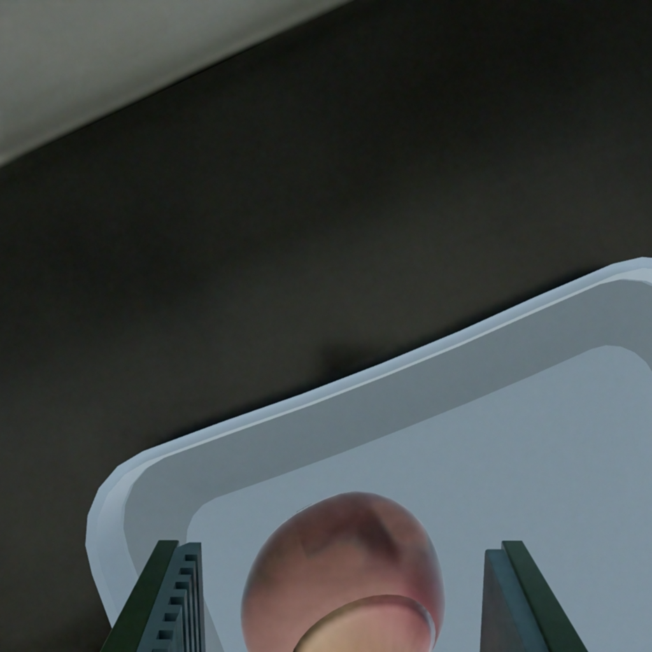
tool-frame up/down offset to point x=170, y=4: 98mm up.
tool-frame up/down offset to point x=496, y=62: 93mm up.
tool-frame up/down offset to point x=215, y=165: 72mm up.
point x=215, y=165 forward offset from the jaw tips along the approach axis: 45mm.
side shift to align with point x=496, y=62: 32mm right.
end effector to point x=170, y=4 axial: 16mm.
lateral correction for point x=170, y=4: Left.
